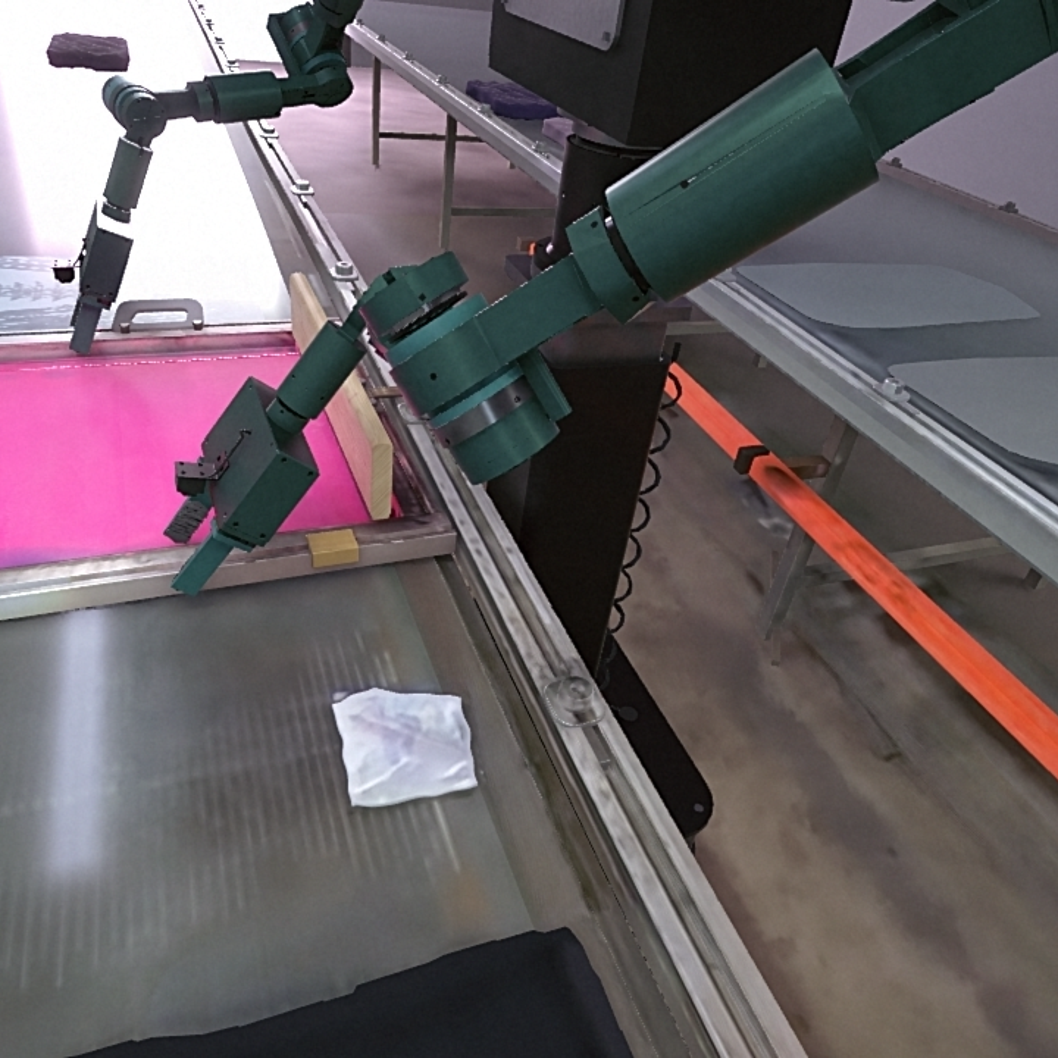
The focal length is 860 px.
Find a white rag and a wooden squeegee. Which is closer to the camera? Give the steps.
White rag: pixel (409, 742), depth ≈ 70.5 cm
Wooden squeegee: pixel (351, 418), depth ≈ 92.3 cm
Comparison: 70.5 < 92.3
Answer: white rag
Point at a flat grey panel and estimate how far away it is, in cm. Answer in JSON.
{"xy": [863, 300], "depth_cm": 176.7}
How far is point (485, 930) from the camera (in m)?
0.588
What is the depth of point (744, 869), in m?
1.536
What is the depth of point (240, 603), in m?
0.824
